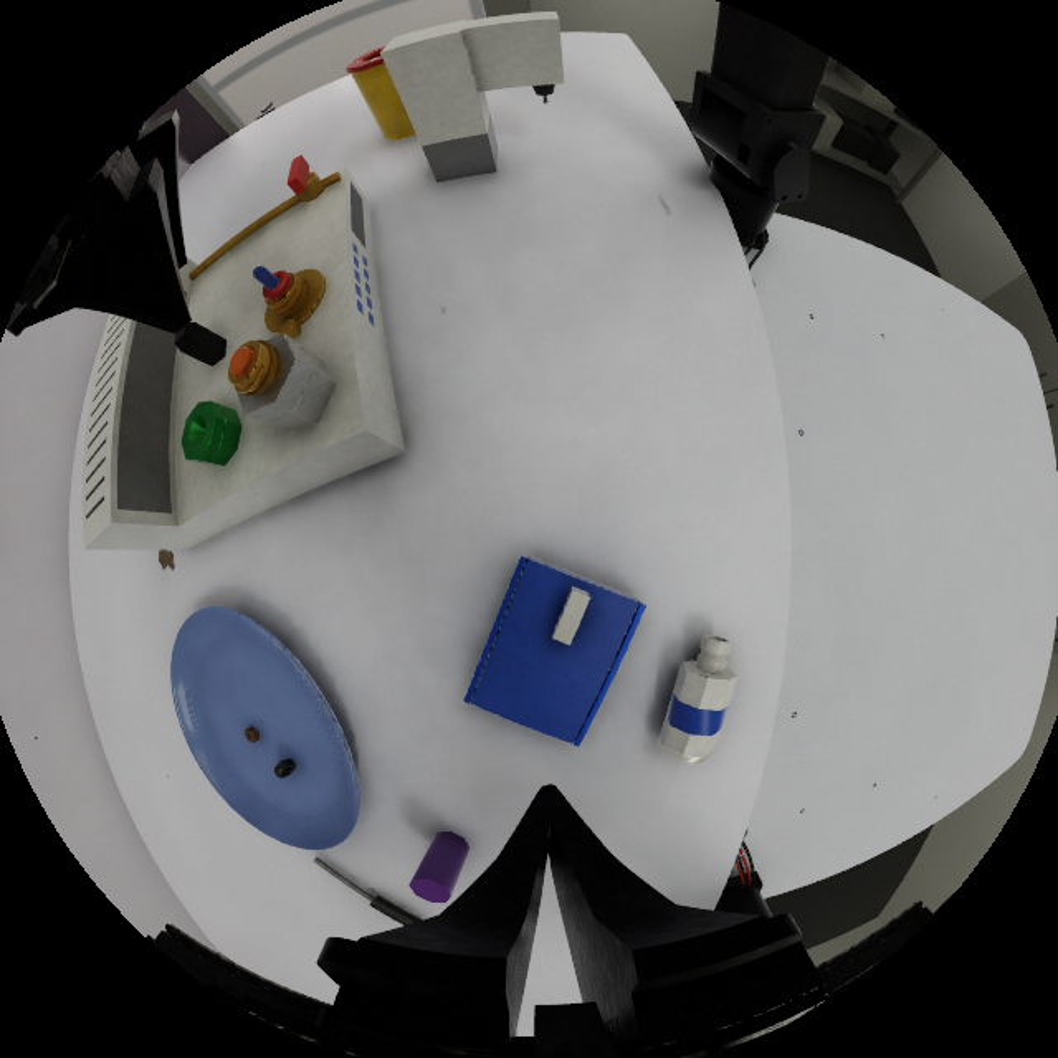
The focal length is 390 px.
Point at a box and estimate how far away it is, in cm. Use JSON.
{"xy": [559, 675], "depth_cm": 16.7}
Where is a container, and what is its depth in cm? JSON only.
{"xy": [711, 700], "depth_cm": 15.3}
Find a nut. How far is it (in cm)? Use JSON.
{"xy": [217, 420], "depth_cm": 14.6}
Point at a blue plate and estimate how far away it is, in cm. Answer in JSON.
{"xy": [228, 675], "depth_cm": 21.0}
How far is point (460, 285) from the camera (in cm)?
20.3
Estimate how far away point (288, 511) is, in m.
0.21
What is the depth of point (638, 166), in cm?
19.3
